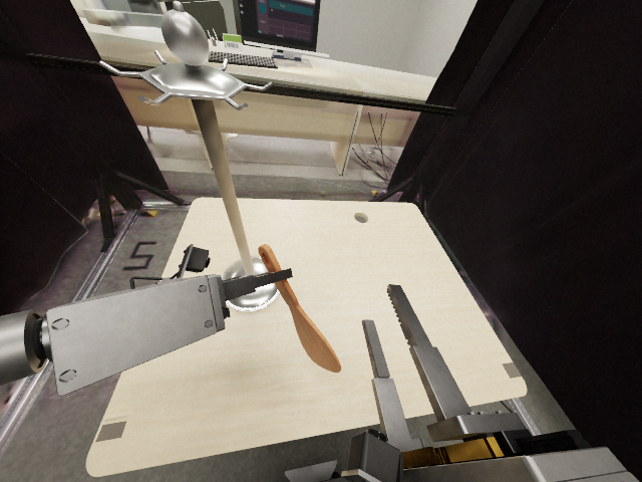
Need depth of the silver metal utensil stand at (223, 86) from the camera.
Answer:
About 17.3cm.
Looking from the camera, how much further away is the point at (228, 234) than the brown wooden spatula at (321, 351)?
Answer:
About 26.8cm.
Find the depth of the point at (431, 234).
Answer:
About 67.8cm.
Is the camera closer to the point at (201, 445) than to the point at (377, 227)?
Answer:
Yes.
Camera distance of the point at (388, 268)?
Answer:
About 56.1cm.
